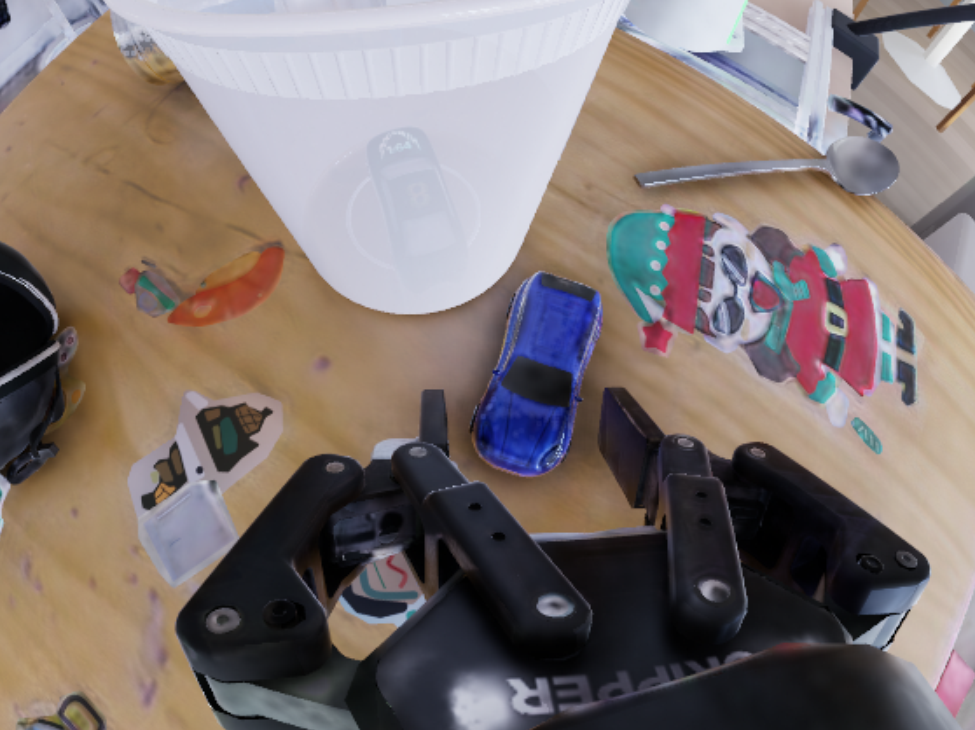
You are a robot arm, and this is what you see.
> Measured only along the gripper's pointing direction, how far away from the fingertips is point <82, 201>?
3.3 inches.
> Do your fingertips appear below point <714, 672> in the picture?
No.
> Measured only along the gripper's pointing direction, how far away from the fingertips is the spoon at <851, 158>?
3.3 inches.
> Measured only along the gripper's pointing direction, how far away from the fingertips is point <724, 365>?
0.9 inches.
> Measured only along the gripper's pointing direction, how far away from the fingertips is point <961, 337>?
1.1 inches.
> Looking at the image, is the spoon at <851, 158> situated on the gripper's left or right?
Right.
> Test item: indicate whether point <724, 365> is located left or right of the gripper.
Right.
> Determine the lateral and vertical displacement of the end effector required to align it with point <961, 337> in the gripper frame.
9.8 inches to the right and 1.1 inches up.
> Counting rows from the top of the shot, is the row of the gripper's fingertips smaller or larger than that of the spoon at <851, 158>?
Larger.
